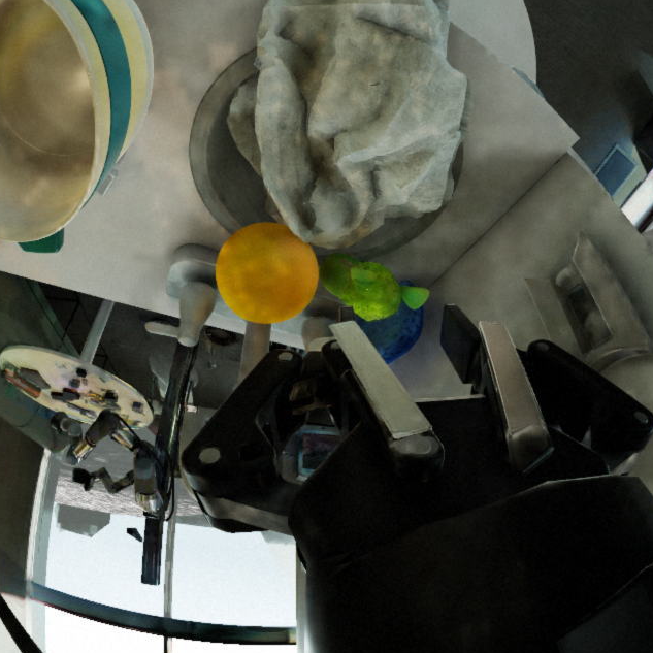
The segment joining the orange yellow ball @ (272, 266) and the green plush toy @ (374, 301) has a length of 6 cm.
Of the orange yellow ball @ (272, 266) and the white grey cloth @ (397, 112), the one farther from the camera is the orange yellow ball.
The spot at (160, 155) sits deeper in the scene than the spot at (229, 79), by 3 cm.
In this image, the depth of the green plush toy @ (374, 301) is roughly 21 cm.
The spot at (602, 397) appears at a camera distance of 8 cm.
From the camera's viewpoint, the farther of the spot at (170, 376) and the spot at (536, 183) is the spot at (170, 376).
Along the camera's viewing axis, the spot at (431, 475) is 7 cm out.
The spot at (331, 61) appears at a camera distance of 12 cm.
